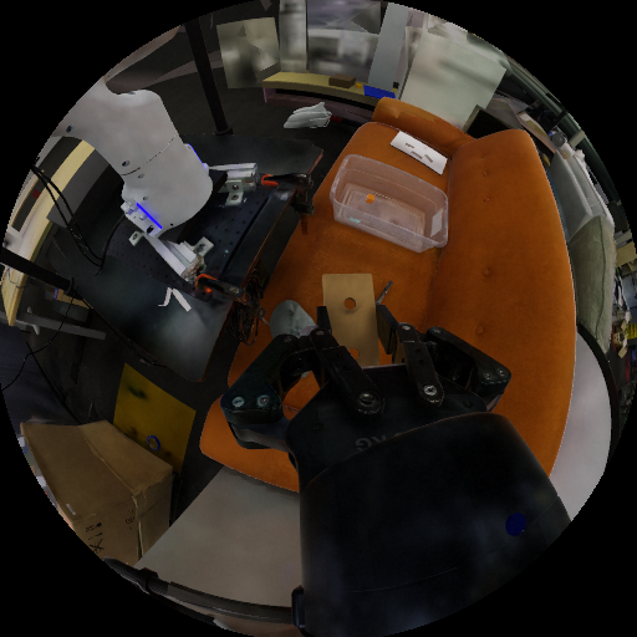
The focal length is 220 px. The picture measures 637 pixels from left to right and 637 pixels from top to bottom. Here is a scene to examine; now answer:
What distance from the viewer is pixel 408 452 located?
3.6 centimetres

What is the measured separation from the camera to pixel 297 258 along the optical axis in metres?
0.716

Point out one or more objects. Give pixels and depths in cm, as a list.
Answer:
- white board (436, 164): 84.0 cm
- clear plastic bin (417, 215): 76.3 cm

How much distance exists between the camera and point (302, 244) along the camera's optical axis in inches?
28.66

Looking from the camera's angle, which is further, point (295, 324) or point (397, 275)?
point (397, 275)

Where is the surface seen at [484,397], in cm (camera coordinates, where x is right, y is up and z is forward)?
(7.8, -3.7, 8.1)

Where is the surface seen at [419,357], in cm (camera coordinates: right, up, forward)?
(4.6, -1.8, 9.2)

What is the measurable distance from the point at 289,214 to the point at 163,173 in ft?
3.583

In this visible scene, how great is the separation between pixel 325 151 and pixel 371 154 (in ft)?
2.530

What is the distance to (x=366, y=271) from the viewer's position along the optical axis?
2.321ft

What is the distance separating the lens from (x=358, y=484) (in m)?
0.035

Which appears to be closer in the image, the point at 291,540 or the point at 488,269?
the point at 291,540

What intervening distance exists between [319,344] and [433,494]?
0.293 ft

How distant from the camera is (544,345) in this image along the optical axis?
32.0cm

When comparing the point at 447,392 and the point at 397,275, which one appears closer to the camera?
the point at 447,392

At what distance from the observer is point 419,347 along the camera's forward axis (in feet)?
0.326

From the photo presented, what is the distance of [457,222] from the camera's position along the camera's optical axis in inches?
27.48

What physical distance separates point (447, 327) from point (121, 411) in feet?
5.852
